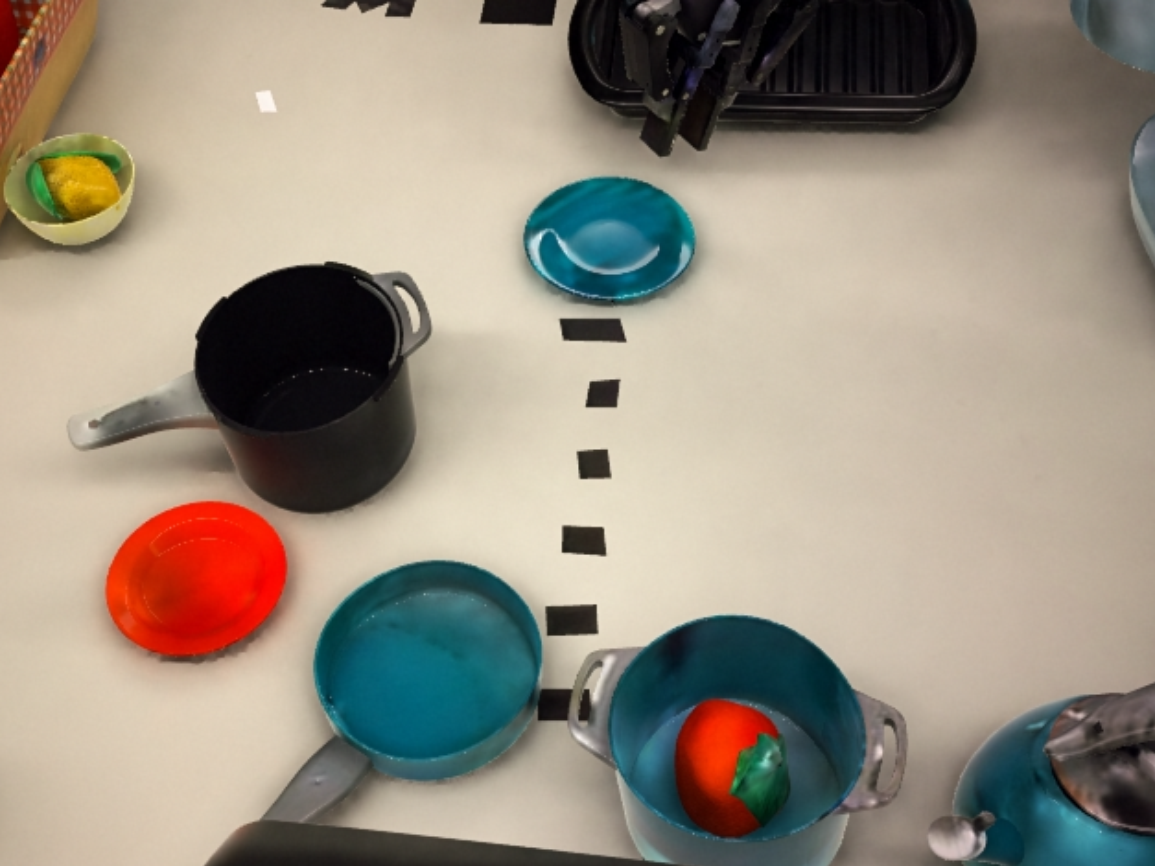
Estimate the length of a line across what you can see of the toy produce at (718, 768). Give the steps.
Physical size ≈ 5.2 cm
Edges: (674, 768), (787, 768)
Size in pixels = 787 - 674 = 113 px
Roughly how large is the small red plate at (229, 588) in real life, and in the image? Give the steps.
Physical size ≈ 9.6 cm
Edges: (108, 608), (283, 549)
Size in pixels = sqrt((283 - 108)^2 + (608 - 549)^2) = 185 px
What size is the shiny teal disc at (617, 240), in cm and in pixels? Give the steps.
Physical size ≈ 10.3 cm
Edges: (523, 240), (694, 240)
Size in pixels = 694 - 523 = 171 px
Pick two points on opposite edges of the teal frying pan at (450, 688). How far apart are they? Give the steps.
Physical size ≈ 10.7 cm
Edges: (313, 675), (515, 740)
Size in pixels = sqrt((515 - 313)^2 + (740 - 675)^2) = 212 px
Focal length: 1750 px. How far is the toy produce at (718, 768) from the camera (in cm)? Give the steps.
Distance = focal length * physical size / size in pixels = 1750 * 5.2 / 113 = 80.5 cm
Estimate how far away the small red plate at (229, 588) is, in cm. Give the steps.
Distance = focal length * physical size / size in pixels = 1750 * 9.6 / 185 = 90.8 cm
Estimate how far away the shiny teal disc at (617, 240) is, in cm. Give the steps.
Distance = focal length * physical size / size in pixels = 1750 * 10.3 / 171 = 105.4 cm
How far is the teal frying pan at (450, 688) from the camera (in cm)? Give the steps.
Distance = focal length * physical size / size in pixels = 1750 * 10.7 / 212 = 88.3 cm
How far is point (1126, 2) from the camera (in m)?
0.896
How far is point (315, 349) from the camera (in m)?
1.012
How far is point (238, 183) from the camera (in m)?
1.131
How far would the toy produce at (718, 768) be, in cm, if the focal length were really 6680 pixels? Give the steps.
Distance = focal length * physical size / size in pixels = 6680 * 5.2 / 113 = 307.4 cm
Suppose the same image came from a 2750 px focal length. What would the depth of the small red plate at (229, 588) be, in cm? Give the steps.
Distance = focal length * physical size / size in pixels = 2750 * 9.6 / 185 = 142.7 cm
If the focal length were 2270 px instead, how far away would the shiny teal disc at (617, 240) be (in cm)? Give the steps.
Distance = focal length * physical size / size in pixels = 2270 * 10.3 / 171 = 136.7 cm
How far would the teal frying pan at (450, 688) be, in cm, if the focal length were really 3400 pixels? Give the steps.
Distance = focal length * physical size / size in pixels = 3400 * 10.7 / 212 = 171.6 cm
